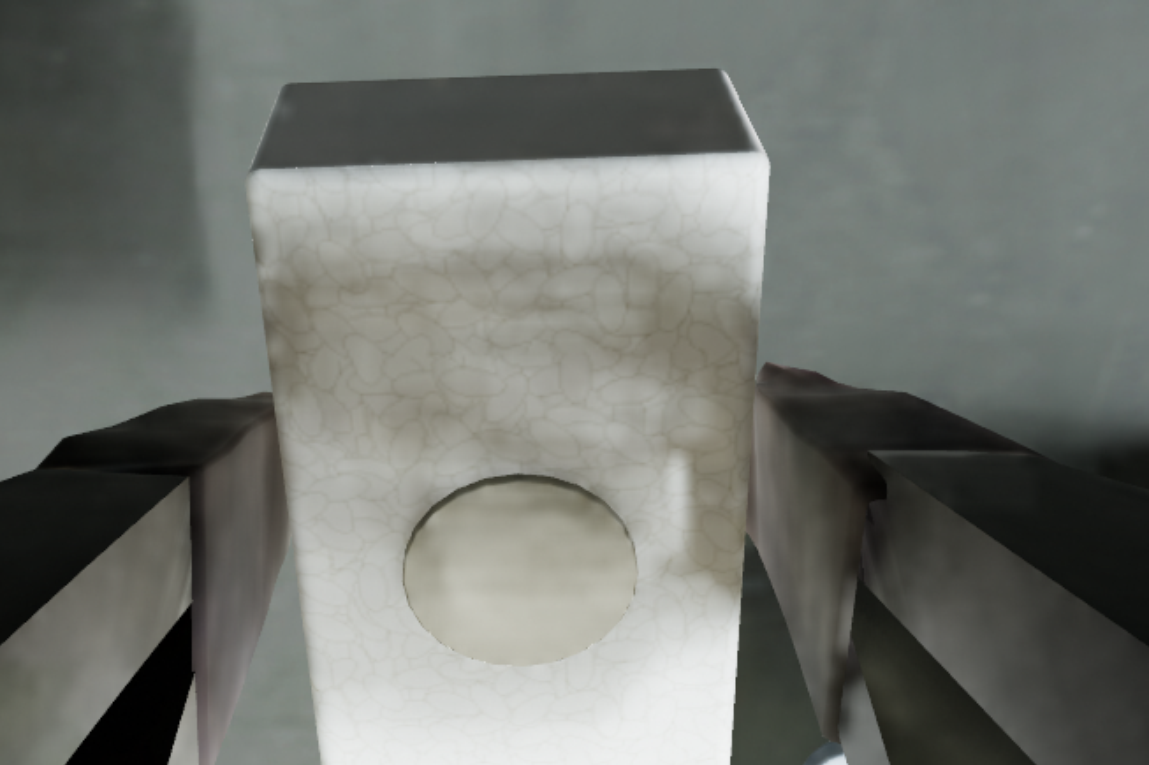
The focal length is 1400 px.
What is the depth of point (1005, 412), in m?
0.237
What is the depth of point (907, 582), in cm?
8.8
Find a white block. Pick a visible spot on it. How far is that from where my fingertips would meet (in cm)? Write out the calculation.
Where the fingertips would meet: pixel (512, 413), depth ≈ 12.4 cm
White block: pixel (534, 268), depth ≈ 9.9 cm
Ahead = object depth − fingertip depth = 9.9 − 12.4 = -2.5 cm
Right of the fingertips ≈ 0.1 cm
Down from the fingertips ≈ -1.1 cm
Straight-line distance = √(ahead² + right² + down²) = √((-2.5)² + 0.1² + (-1.1)²) = 2.7 cm
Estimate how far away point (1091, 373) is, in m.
0.233
